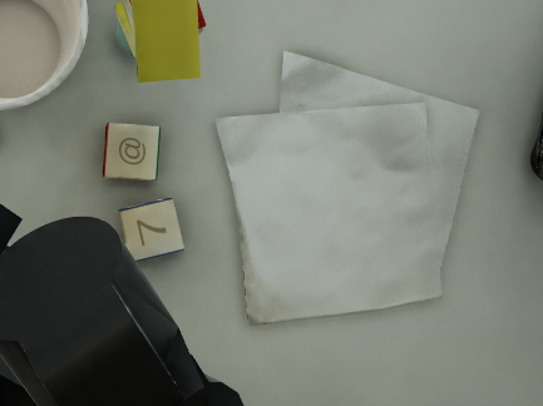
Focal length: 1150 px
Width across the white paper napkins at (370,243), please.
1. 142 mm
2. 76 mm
1
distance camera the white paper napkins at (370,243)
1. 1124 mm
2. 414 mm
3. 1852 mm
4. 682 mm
4
